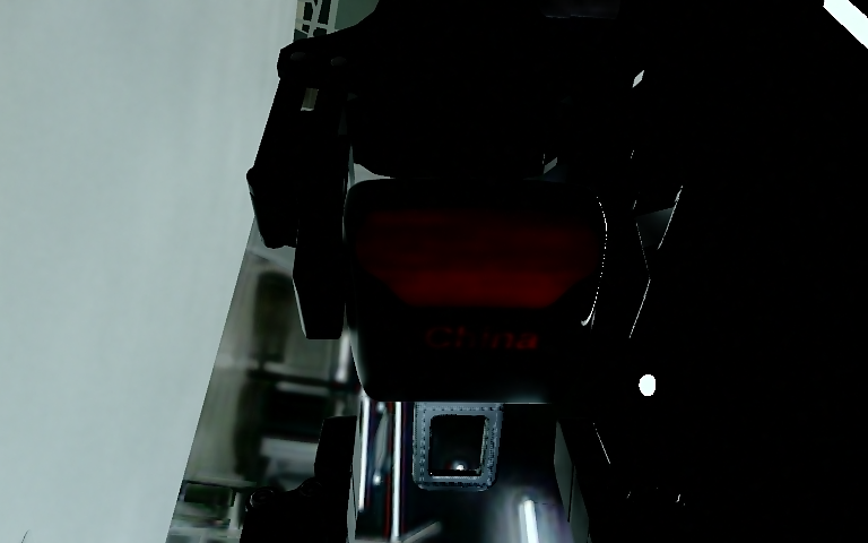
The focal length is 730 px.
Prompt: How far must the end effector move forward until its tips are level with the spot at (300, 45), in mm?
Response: The forward offset of the spot at (300, 45) from the gripper's fingertips along the gripper's pointing direction is 44 millimetres.

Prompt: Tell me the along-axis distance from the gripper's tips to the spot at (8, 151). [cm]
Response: The remaining forward travel before the fingers are even with the spot at (8, 151) is 18.6 centimetres.

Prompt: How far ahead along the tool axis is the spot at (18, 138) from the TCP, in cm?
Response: For the fingertips to be even with the spot at (18, 138), the arm must advance 19.7 centimetres.

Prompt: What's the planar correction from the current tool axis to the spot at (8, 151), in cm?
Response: The in-plane displacement from the gripper axis to the spot at (8, 151) amounts to 19.6 centimetres to the left and 2.3 centimetres up.

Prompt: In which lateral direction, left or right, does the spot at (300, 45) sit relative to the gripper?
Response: The side of the gripper that the spot at (300, 45) is on is the left.

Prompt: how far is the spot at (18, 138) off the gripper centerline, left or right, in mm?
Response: The horizontal offset in the image from the tool tip to the spot at (18, 138) is 196 millimetres to the left.

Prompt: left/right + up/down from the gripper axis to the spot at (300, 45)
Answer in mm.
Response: The in-plane displacement from the gripper axis to the spot at (300, 45) amounts to 38 millimetres to the left and 90 millimetres up.

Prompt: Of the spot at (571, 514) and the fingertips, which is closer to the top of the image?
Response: The fingertips are closer to the top edge than the spot at (571, 514).

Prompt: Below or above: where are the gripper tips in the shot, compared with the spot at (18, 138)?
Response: In the shot, the gripper tips are below the spot at (18, 138).

